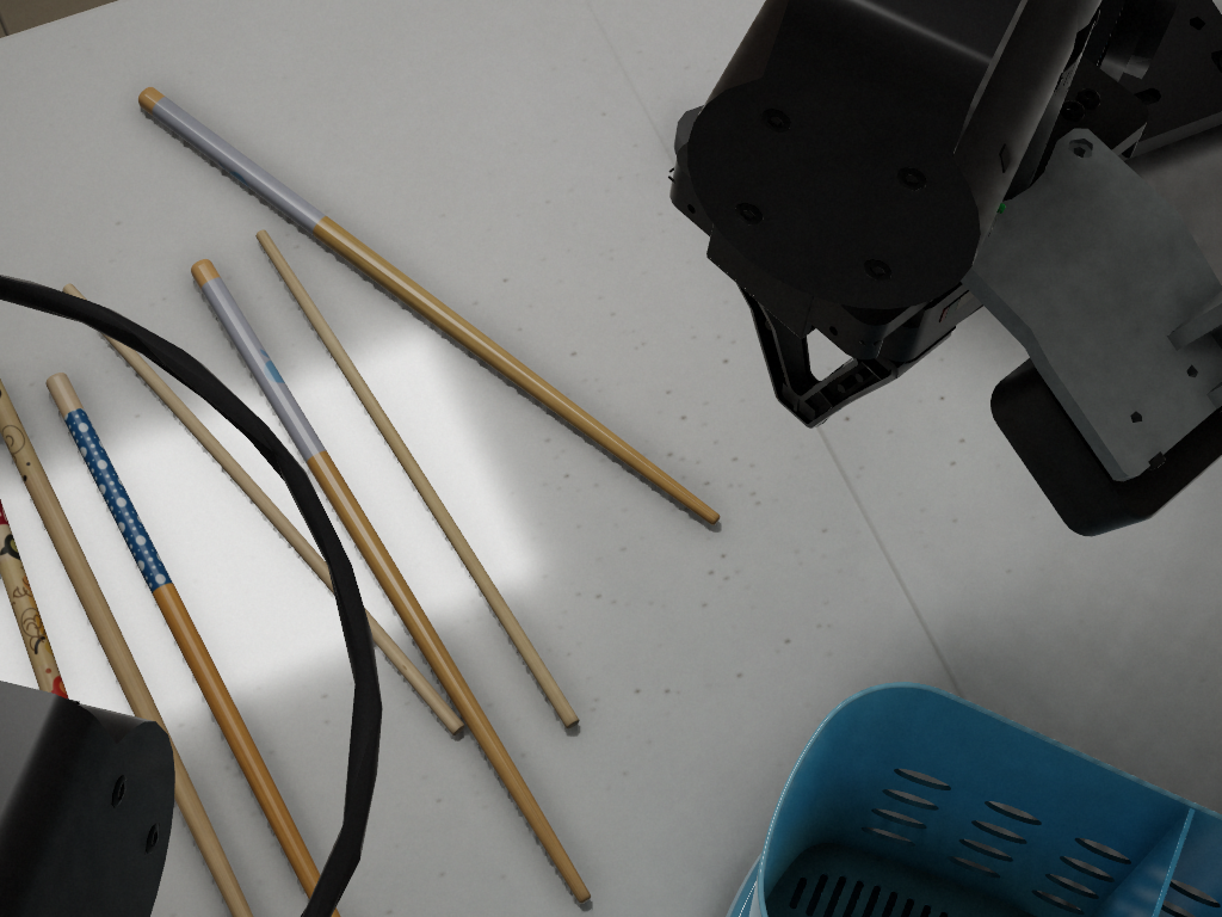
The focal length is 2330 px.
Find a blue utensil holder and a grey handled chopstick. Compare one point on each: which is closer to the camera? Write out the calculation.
Blue utensil holder: pixel (837, 792), depth ≈ 63.7 cm
Grey handled chopstick: pixel (306, 221), depth ≈ 76.8 cm
Comparison: 63.7 < 76.8
Closer to the camera: blue utensil holder
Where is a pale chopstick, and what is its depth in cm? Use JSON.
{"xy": [37, 654], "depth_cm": 69.9}
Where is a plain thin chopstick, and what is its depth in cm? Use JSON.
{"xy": [455, 539], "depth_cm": 72.6}
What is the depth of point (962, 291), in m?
0.53
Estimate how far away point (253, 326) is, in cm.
75.8
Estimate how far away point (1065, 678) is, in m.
0.73
